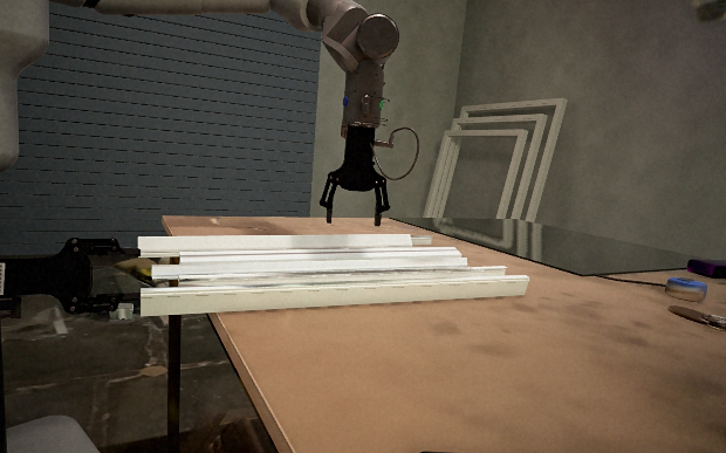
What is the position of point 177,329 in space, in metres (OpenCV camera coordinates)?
(-0.444, 0.246, 1.089)

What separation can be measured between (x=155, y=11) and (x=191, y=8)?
2.37 inches

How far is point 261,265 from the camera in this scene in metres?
0.639

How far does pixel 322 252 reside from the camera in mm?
753

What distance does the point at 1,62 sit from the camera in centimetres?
62.8

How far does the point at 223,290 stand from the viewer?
48.0 cm

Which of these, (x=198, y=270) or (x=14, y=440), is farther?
(x=14, y=440)

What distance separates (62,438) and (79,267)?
2.270 ft

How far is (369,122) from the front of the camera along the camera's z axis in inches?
26.47

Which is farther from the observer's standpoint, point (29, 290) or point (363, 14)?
point (363, 14)

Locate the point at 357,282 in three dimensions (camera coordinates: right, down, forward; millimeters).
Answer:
(-6, 67, 546)

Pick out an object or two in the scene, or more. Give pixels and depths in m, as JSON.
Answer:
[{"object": "blue tape measure", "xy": [683, 286], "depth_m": 0.700}]

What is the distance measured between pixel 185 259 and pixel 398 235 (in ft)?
1.373

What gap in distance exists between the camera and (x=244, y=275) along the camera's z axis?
1.866 ft

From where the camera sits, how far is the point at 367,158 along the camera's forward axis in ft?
2.284

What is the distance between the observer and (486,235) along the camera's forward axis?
1.160 meters

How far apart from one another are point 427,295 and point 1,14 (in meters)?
0.672
